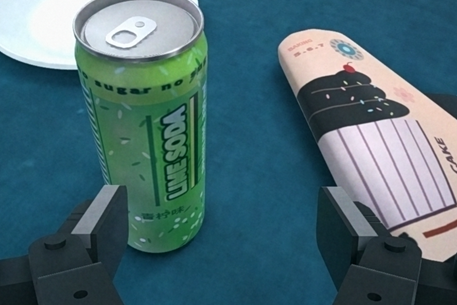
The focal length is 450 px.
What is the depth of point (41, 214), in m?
0.285
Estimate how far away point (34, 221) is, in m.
0.281
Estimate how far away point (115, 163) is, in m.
0.208
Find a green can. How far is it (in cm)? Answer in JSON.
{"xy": [165, 150], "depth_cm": 20.0}
